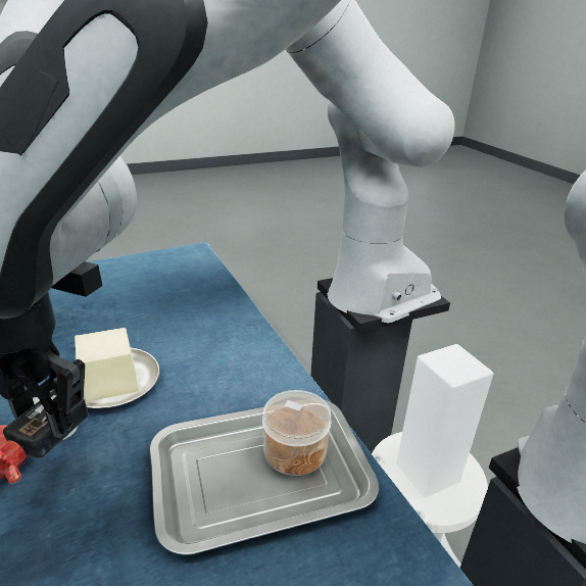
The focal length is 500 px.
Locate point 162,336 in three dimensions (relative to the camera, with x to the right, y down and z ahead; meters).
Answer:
(-0.222, 0.075, 0.860)

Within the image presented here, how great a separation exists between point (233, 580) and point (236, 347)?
39.4 cm

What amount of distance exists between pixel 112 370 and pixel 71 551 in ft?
0.795

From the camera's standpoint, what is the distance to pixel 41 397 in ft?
1.654

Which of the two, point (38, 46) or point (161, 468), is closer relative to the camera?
point (38, 46)

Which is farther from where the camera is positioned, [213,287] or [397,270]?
[213,287]

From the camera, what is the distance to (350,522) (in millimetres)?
558

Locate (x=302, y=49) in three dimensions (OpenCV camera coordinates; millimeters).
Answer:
(13, -319, 664)

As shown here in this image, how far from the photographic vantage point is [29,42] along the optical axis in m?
0.504

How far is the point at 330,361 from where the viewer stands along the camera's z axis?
3.300 feet

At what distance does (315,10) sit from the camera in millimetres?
285

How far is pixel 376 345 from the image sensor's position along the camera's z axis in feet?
3.117

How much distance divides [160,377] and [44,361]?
0.291 metres

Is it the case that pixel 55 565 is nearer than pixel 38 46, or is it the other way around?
pixel 38 46

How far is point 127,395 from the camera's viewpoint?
2.385 ft

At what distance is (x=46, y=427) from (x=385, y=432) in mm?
748

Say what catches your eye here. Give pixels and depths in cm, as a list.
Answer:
- silver rectangular tray (194, 504): 57.1 cm
- pale yellow cube (112, 371): 70.1 cm

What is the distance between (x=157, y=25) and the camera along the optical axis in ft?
0.796
